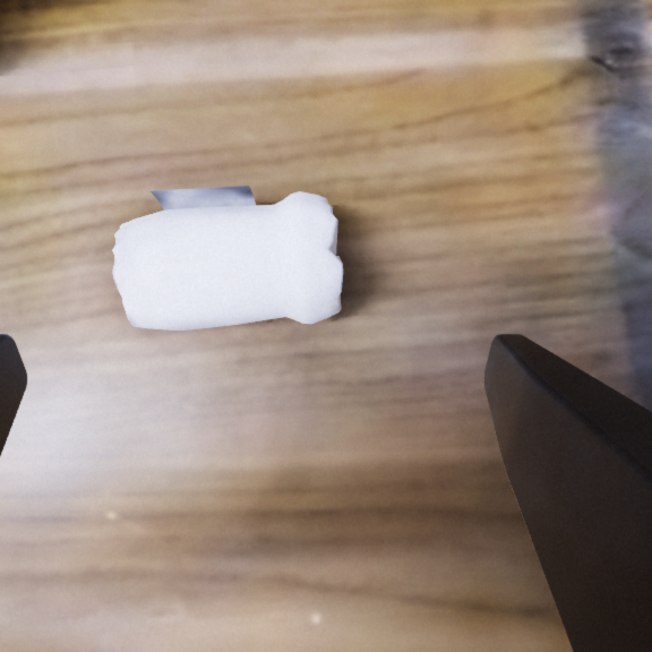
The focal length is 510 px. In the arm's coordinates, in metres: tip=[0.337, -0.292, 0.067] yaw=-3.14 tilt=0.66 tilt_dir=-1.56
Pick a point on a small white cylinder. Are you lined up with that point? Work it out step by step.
Small white cylinder: pixel (169, 277)
Going straight down, the gripper lands at: (277, 363)
Error right in the picture ≈ -0.025 m
Error up in the picture ≈ 0.020 m
Picture right, in the arm's axes = (cos(yaw), sin(yaw)) = (cos(-3.14), sin(-3.14)) = (-1.000, -0.002)
Picture up, in the arm's axes = (-sin(yaw), cos(yaw)) = (0.002, -1.000)
Move = error right * picture right + error up * picture up = -0.025 * (-1.000, -0.002) + 0.020 * (0.002, -1.000) = (0.025, -0.020) m
New position = tip + move = (0.337, -0.292) + (0.025, -0.020) = (0.362, -0.312) m
Distance to move = sqrt(0.025^2 + (-0.020)^2) = 0.032 m
Lined up (within 0.02 m)? 0.032 >= 0.02, so no
